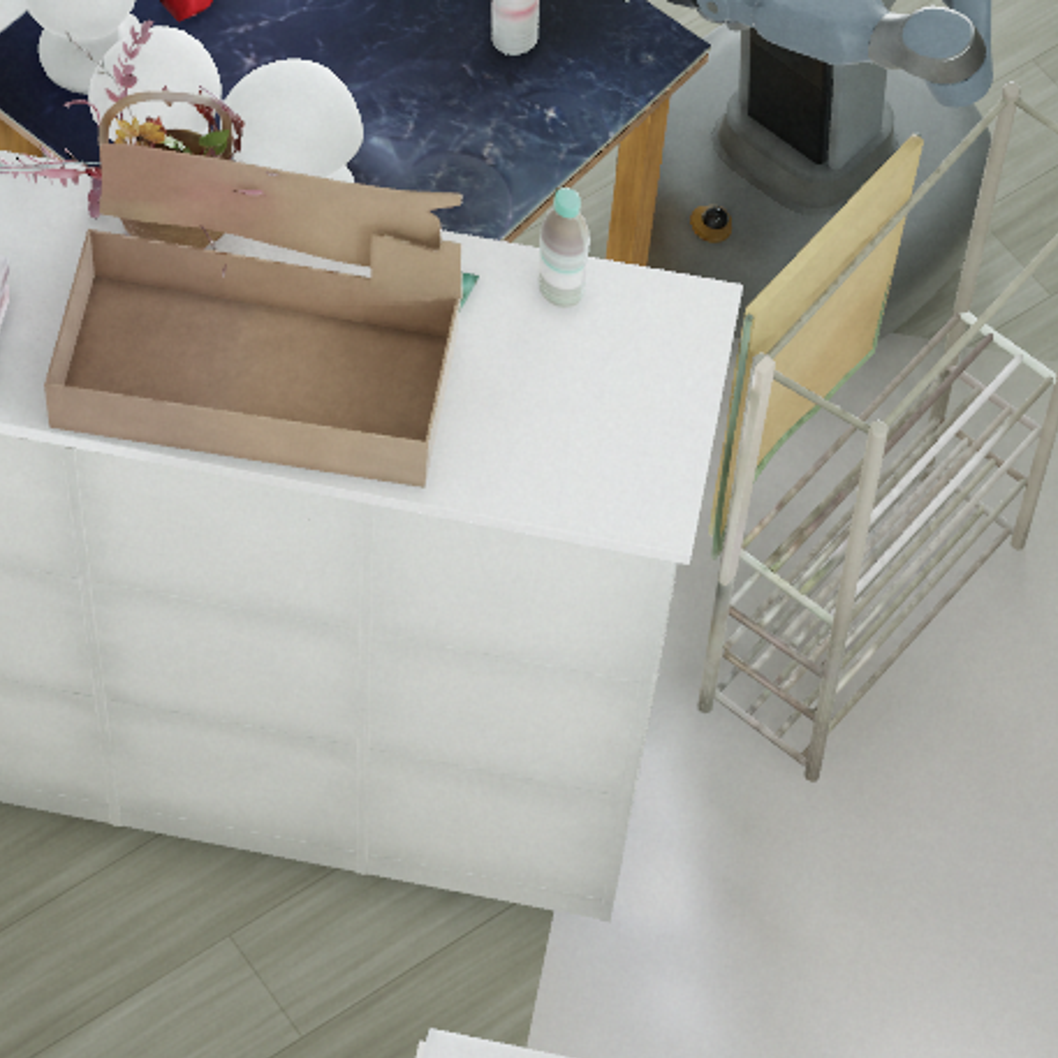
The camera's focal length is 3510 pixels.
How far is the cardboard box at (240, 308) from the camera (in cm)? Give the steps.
Physical size ≈ 49.4 cm
Opposite edges: (74, 282), (455, 343)
Size in the image = √((455 - 74)² + (343 - 282)²) = 386 px
Distance from the camera = focal length · physical size / size in the image = 3510 · 49.4 / 386 = 449.2 cm
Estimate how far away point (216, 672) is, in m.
4.905
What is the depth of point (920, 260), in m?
5.654
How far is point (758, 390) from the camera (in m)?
4.643
